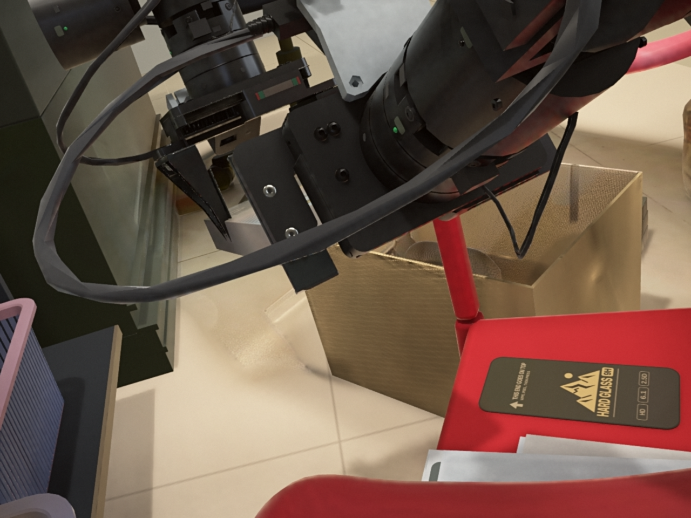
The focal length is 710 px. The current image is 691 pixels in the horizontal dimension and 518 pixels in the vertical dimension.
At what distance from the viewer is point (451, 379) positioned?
0.89 meters

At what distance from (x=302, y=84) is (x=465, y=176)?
0.27 m

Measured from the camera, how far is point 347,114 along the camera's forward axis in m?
0.29

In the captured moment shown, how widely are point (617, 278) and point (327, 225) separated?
83.5cm

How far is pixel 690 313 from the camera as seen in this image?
613mm

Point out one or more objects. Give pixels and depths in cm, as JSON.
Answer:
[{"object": "dark screen protector", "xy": [595, 384], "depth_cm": 56.4}]

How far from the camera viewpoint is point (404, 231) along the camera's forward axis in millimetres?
290

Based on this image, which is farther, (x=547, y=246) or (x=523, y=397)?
(x=547, y=246)

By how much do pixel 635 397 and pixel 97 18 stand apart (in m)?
0.47

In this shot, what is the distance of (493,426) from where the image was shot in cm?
55.2

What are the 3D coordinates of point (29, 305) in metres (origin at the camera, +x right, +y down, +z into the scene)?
(-0.367, 0.054, 0.829)

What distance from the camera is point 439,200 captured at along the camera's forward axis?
29.3cm

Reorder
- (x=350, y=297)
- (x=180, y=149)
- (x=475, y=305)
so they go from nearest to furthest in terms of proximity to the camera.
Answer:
(x=180, y=149) → (x=475, y=305) → (x=350, y=297)

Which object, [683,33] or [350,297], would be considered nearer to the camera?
[683,33]

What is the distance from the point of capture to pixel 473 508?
0.729 feet

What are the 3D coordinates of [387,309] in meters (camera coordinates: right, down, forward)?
(0.053, 0.064, 0.898)

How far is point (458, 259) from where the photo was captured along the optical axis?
2.109 feet

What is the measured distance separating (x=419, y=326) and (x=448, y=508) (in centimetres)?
65.1
